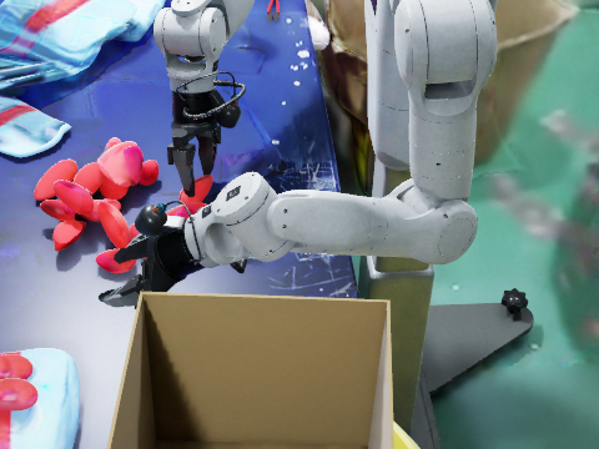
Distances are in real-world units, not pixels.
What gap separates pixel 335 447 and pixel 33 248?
0.619m

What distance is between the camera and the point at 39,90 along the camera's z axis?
2.110 meters

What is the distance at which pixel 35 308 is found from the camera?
1.699 meters

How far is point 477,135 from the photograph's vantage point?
10.698 ft

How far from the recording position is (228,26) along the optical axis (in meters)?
1.805

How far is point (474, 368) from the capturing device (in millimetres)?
2603

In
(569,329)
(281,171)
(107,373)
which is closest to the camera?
(107,373)

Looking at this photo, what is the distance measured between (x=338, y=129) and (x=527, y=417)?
2.995 feet

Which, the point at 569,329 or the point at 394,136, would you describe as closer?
the point at 394,136

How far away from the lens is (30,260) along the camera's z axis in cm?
177.6

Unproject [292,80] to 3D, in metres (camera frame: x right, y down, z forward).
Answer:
(-0.014, -0.285, 2.160)

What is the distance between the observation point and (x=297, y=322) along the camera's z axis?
135.0cm

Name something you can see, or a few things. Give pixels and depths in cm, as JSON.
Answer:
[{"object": "light blue flat packet", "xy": [31, 129], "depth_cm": 199.2}]

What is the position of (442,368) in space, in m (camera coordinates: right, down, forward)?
(0.331, 0.334, 2.526)

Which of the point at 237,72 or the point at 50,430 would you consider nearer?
the point at 50,430

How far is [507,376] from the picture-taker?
2.589 meters

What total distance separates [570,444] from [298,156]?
3.232ft

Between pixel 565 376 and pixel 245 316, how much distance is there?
1456 mm
